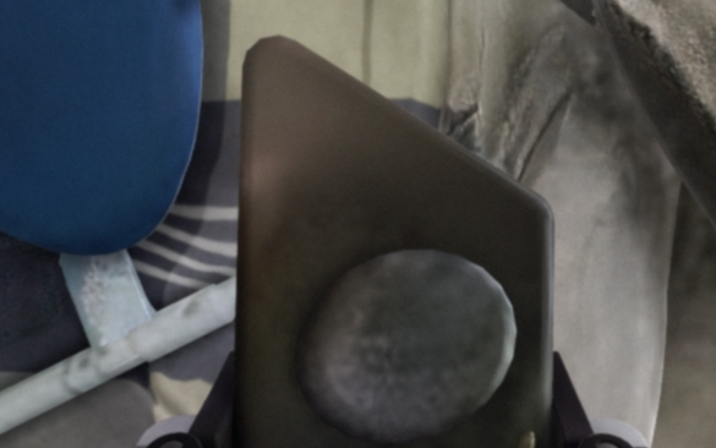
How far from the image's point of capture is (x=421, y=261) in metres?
0.15

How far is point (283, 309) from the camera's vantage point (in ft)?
0.49

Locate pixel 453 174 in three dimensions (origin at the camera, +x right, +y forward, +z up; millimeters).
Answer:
(24, 150, 12)

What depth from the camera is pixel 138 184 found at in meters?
0.30

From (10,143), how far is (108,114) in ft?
0.16

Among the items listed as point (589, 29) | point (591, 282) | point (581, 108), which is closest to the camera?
point (591, 282)

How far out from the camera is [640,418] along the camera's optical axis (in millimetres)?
263

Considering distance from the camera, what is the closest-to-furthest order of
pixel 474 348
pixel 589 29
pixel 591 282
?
pixel 474 348, pixel 591 282, pixel 589 29

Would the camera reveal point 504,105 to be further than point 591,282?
Yes

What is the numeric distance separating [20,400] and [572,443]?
289 mm

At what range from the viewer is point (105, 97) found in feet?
1.01

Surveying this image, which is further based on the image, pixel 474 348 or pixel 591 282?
pixel 591 282

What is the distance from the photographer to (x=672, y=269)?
12.38 inches

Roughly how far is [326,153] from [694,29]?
0.16 m

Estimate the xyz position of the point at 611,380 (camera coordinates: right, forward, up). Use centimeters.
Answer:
(10.9, 25.8, -6.7)

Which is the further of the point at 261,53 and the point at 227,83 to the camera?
the point at 227,83

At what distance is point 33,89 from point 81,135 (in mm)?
34

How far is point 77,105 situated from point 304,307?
21.5 cm

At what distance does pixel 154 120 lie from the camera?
0.30 m

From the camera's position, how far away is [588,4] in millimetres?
344

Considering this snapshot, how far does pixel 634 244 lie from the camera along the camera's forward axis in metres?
0.28

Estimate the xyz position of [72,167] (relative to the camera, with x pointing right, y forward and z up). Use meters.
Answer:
(-0.135, 0.304, 0.027)

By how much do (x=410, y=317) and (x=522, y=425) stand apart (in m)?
0.04
